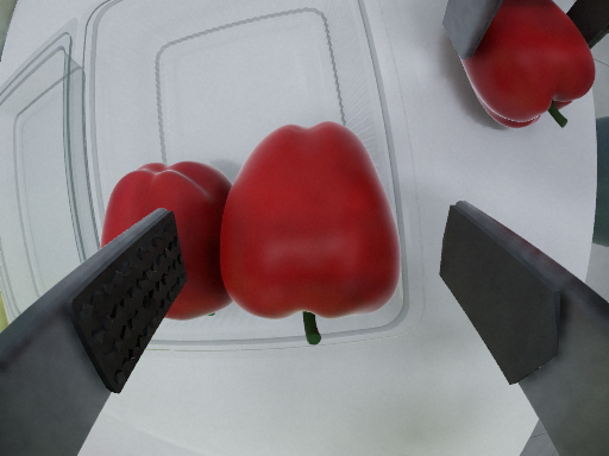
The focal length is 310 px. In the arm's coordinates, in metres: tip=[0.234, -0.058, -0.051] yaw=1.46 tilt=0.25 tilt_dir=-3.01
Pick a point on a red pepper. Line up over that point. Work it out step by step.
Red pepper: pixel (327, 201)
Spot straight below the gripper: (314, 237)
Offset right in the image ≈ 0.005 m
Offset up in the image ≈ 0.012 m
Image right, in the arm's axes = (cos(yaw), sin(yaw)) = (cos(1.46), sin(1.46)) = (0.111, 0.994)
Image up, in the arm's axes = (-sin(yaw), cos(yaw)) = (-0.994, 0.111)
Move = offset right * image right + offset up * image up = 0.005 * (0.111, 0.994) + 0.012 * (-0.994, 0.111) = (-0.011, 0.006) m
New position = tip + move = (0.234, -0.058) + (-0.011, 0.006) = (0.223, -0.052) m
Distance to move = sqrt((-0.011)^2 + 0.006^2) = 0.013 m
Lined up to begin with (within 0.02 m)? 0.013 < 0.02, so yes
